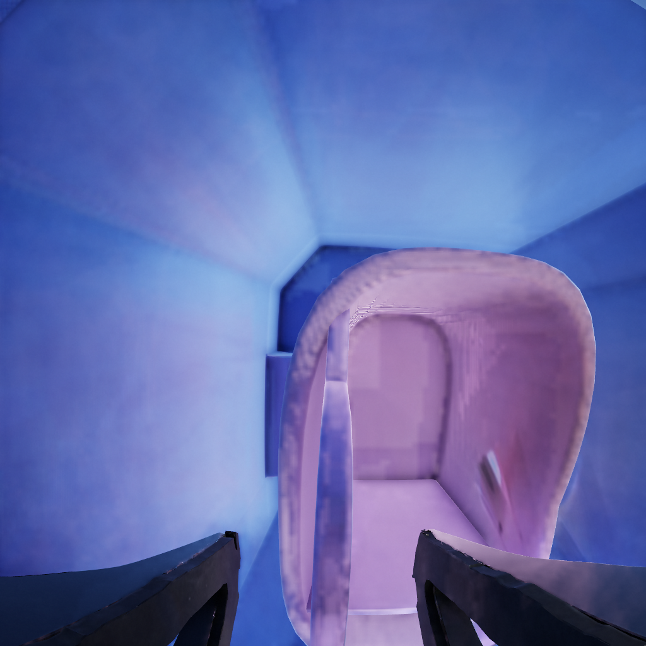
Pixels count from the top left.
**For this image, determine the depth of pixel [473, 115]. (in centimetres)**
about 9 cm

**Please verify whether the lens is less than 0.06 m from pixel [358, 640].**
no

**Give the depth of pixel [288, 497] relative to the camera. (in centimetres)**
about 11 cm

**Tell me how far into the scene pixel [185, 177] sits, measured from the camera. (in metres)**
about 0.08 m

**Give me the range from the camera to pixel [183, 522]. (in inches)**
about 4 in

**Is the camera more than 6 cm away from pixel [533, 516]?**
yes

